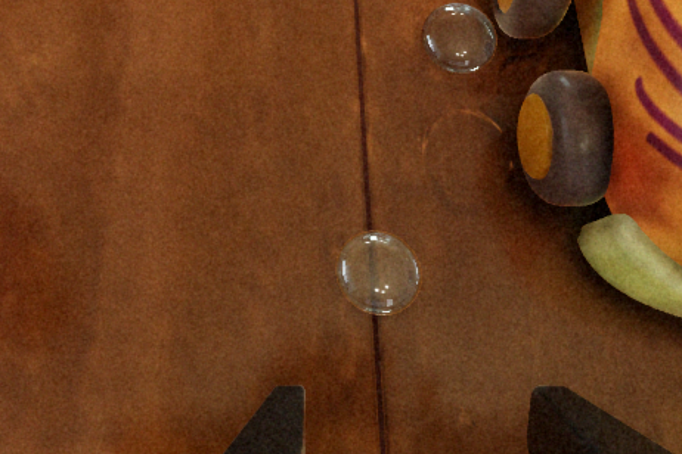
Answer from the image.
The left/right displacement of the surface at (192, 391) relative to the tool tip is 4cm left.
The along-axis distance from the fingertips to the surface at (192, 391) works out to 3cm.
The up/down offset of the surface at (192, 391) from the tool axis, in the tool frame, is 2cm down.
